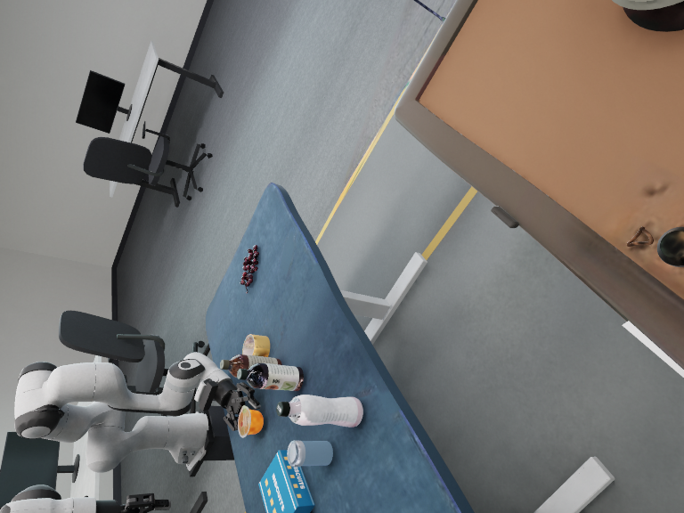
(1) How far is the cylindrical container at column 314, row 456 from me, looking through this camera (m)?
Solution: 1.13 meters.
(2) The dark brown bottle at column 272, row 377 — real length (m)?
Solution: 0.16 meters.
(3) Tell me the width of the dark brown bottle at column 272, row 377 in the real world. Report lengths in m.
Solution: 0.07 meters.
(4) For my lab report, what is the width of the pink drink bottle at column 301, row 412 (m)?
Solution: 0.05 meters.
